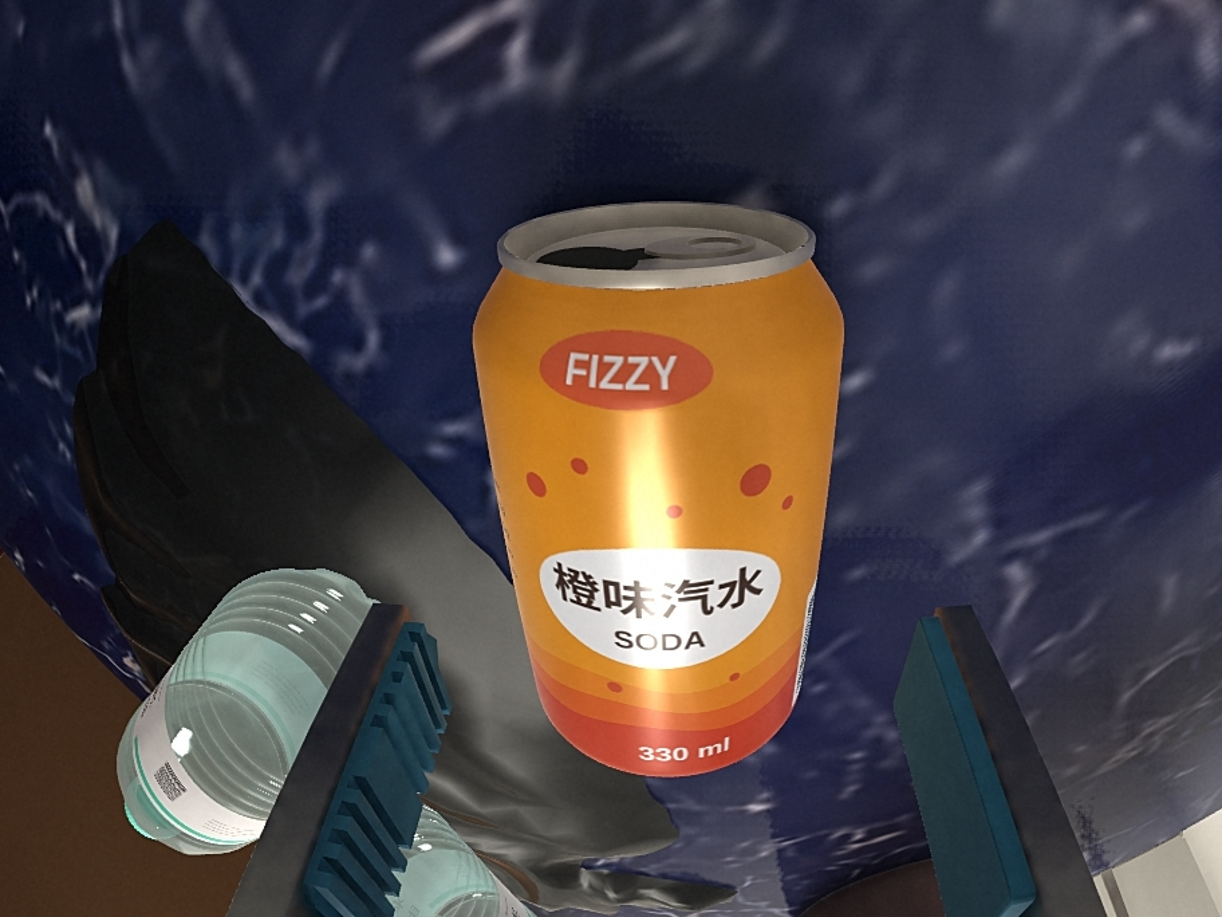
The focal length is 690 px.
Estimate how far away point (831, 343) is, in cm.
10.6
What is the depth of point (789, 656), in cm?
13.3
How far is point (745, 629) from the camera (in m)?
0.118
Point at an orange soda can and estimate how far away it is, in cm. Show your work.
Position in the image: (698, 606)
Edges: (495, 488), (827, 488)
Apparent size = 827 − 495 = 332 px
True size ≈ 5.7 cm
Depth = focal length × true size ÷ apparent size = 690 × 5.7 ÷ 332 = 11.8 cm
